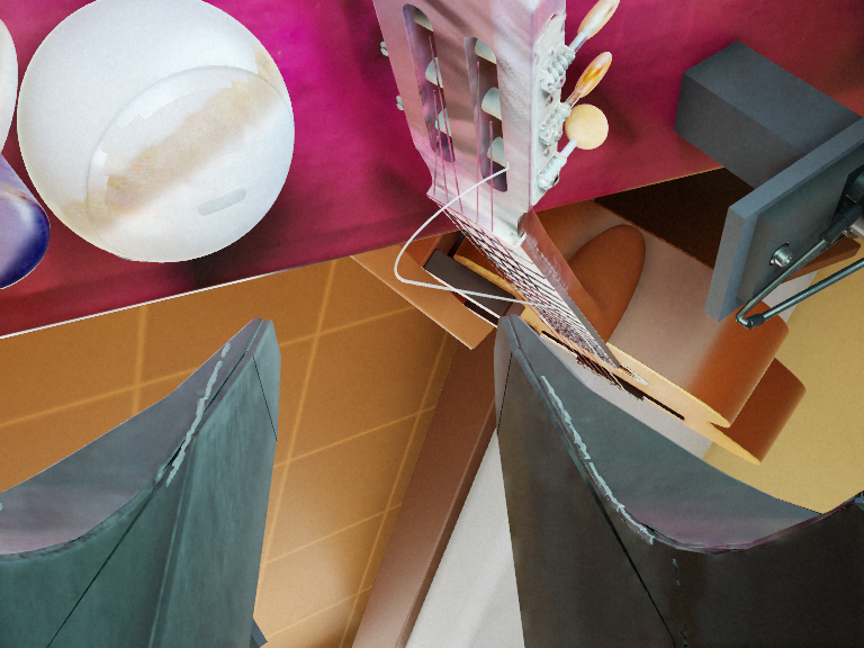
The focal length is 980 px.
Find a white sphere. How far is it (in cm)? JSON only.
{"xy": [98, 107], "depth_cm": 33.5}
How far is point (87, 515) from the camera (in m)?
0.079
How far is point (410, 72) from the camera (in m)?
0.392
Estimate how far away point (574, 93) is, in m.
0.376
